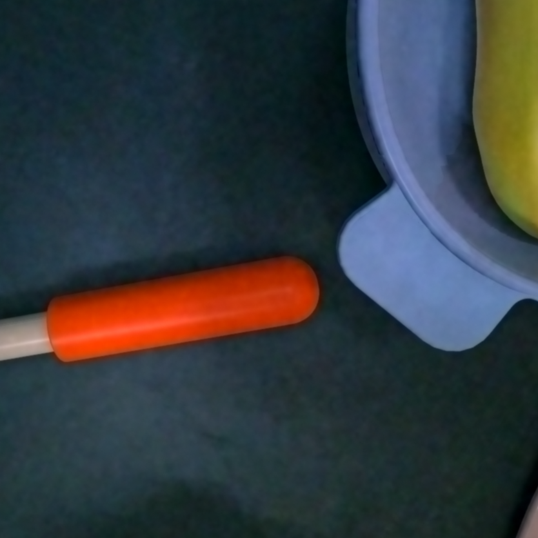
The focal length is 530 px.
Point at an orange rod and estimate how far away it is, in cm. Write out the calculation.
Position in the image: (239, 302)
Edges: (62, 295), (73, 360)
Span in pixels = sqrt((73 - 62)**2 + (360 - 295)**2) = 66 px
Physical span ~ 1.9 cm
Depth = focal length * physical span / span in pixels = 530 * 1.9 / 66 = 15.3 cm
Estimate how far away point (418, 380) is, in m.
0.17
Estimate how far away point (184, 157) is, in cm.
15.4
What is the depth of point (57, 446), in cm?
18.5
